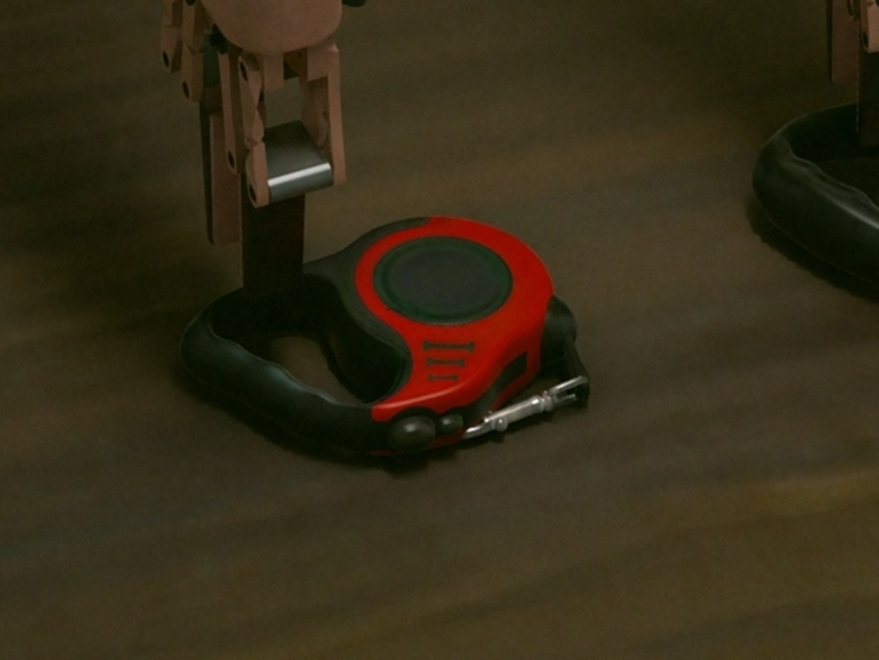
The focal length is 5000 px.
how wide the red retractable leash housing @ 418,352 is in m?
approx. 0.12 m
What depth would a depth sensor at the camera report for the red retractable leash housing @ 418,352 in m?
approx. 1.69 m
